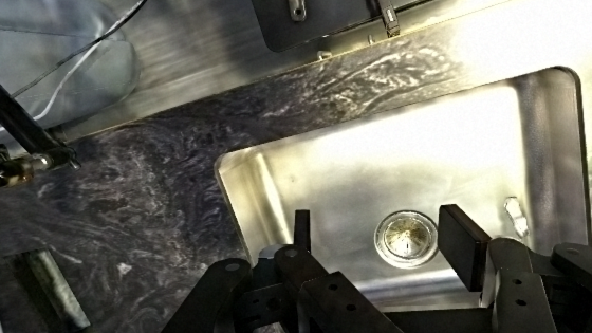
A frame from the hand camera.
Q1. I'd like the distance from the camera to the surface at (520, 61). Answer in a sentence.
A1. I'd say 45 cm.

Q2. you need to point at the surface at (520, 61) - up or down in your camera picture? Answer in a sentence.
A2. The gripper should go up.

Q3. Identify whether the surface at (520, 61) is left or right of the gripper in the image. Answer in a sentence.
A3. The answer is right.

